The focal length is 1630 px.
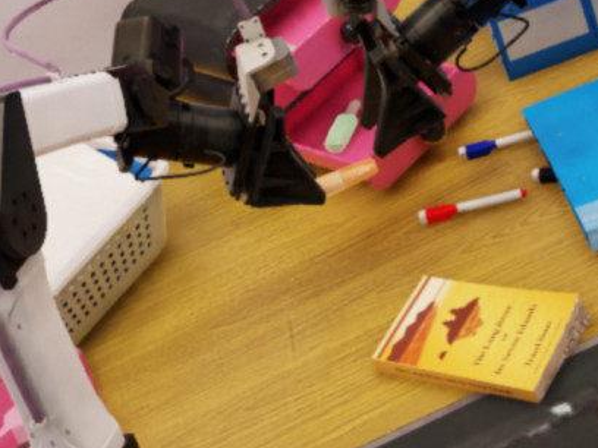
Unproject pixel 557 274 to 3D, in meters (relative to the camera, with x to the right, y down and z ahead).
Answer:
(0.244, 0.048, 1.534)

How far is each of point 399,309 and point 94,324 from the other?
349 mm

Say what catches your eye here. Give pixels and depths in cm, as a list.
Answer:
- green highlighter (349, 119): 179.8 cm
- white basket (156, 207): 174.7 cm
- white marker (462, 205): 164.6 cm
- orange book (471, 338): 148.1 cm

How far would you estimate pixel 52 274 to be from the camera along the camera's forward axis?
1687 mm

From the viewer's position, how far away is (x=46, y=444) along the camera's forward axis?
131.1cm

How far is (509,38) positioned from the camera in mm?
1759

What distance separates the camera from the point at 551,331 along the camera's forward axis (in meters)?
1.442

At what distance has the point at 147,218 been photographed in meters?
1.742

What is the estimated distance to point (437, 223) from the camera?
1.657 meters

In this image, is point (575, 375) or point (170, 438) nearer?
point (575, 375)

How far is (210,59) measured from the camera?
1740 mm

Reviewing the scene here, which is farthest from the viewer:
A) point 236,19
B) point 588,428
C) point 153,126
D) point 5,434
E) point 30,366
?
point 236,19

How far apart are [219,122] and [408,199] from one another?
0.271 metres

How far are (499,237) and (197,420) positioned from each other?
34.5 centimetres

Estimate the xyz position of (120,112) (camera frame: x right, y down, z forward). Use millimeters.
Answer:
(-153, -97, 1411)

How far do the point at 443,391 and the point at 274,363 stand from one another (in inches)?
7.55

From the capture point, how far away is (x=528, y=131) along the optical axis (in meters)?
1.698

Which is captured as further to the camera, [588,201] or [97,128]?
[588,201]
